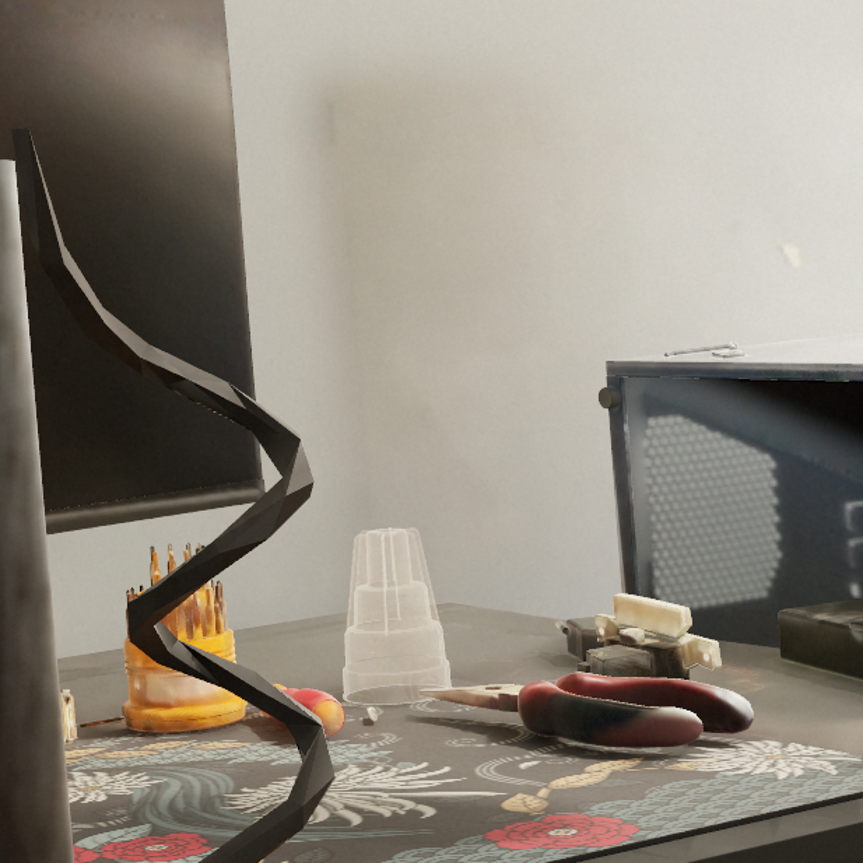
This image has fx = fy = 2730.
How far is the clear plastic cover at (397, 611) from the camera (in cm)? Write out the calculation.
Actual size ≈ 8.0 cm
Edges: (397, 528), (397, 703)
Size in pixels = 703 − 528 = 175 px
Distance = focal length × actual size ÷ size in pixels = 2730 × 8.0 ÷ 175 = 124.8 cm
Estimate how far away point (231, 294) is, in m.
1.374
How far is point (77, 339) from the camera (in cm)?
132.0
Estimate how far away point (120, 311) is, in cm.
133.5
